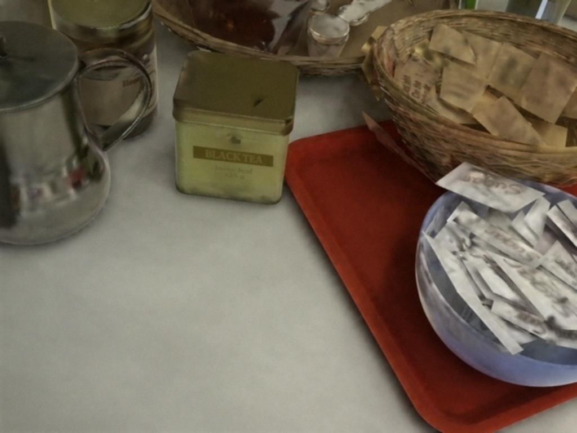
Checking: how far is the spot at (271, 349) from the spot at (160, 314)?
[A] 7.9 cm
[B] 4.5 cm
[C] 14.0 cm
[D] 2.5 cm
A
Checking: how far is the light brown sachet at (551, 74) from the silver teapot at (66, 172)?
[A] 63.0 cm
[B] 25.6 cm
[C] 40.2 cm
C
Checking: how far is the spot at (453, 414) from the tea tin at (206, 163)?
[A] 10.0 cm
[B] 6.3 cm
[C] 15.7 cm
[D] 24.6 cm
D
Checking: how far is the spot at (393, 34) from the spot at (351, 29)?
[A] 31.7 cm
[B] 14.8 cm
B
Checking: how far is the spot at (146, 162) from the spot at (65, 5)?
[A] 2.6 cm
[B] 4.5 cm
[C] 13.3 cm
[D] 7.7 cm
C
Does the spot at (453, 414) lie farther from the camera than the light brown sachet at (551, 74)?
[A] Yes
[B] No
B
Which has the lower depth value, the spot at (160, 314) or the spot at (351, 29)?
[A] the spot at (160, 314)
[B] the spot at (351, 29)
A
